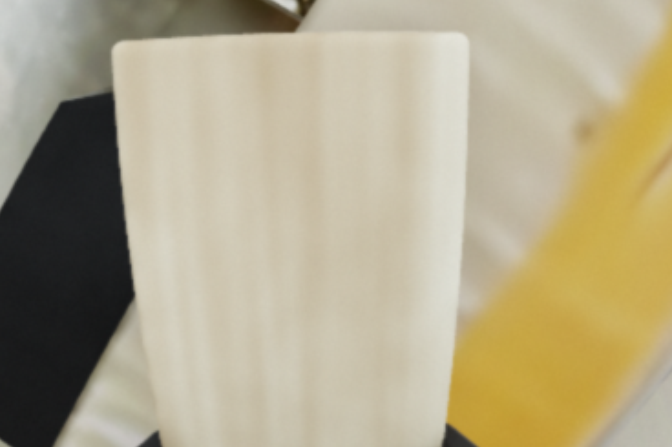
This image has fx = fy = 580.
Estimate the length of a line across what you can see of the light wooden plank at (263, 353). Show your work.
True size: about 4.7 cm
Opposite edges: (144, 356), (452, 349)
Size in the image = sqrt((452 - 144)^2 + (356 - 349)^2) = 308 px
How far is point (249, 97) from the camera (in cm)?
7.4
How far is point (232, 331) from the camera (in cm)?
8.2
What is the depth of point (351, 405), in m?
0.086
